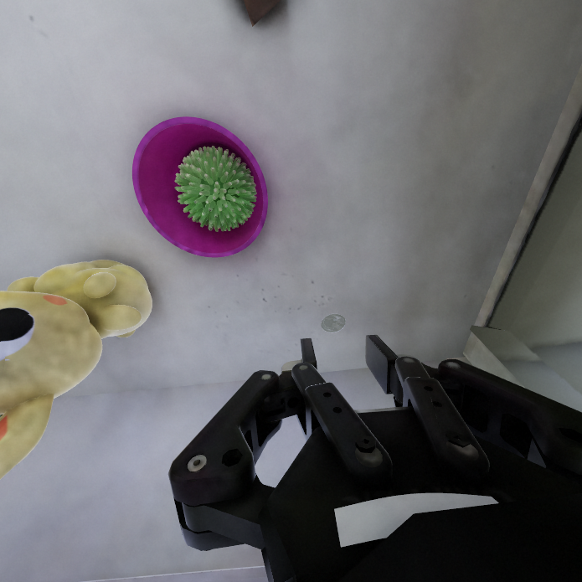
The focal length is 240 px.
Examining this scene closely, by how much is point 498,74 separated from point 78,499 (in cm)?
35.7

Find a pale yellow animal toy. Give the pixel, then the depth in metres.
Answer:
[91,303], 0.128 metres

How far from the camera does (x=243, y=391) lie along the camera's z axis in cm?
10.1

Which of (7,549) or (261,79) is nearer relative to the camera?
(261,79)

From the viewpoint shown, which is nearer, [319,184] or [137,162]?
[137,162]

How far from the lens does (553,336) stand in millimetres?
141

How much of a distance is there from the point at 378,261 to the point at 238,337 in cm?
12.8

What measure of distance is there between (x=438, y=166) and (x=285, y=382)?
14.5 cm

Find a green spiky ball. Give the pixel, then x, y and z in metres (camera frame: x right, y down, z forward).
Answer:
(213, 194), at (-0.034, -0.042, 0.109)

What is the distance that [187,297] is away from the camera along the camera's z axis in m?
0.183

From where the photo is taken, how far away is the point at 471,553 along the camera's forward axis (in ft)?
0.090

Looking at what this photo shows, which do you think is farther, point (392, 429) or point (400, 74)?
point (400, 74)

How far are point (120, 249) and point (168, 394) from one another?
147 mm

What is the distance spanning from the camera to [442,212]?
0.154m

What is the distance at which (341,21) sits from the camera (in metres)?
0.109

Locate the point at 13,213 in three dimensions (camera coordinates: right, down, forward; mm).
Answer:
(-163, -44, 147)

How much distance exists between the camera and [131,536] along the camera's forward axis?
0.483 ft

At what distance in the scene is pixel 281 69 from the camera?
0.116m

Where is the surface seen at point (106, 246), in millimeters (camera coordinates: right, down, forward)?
(-119, -28, 160)
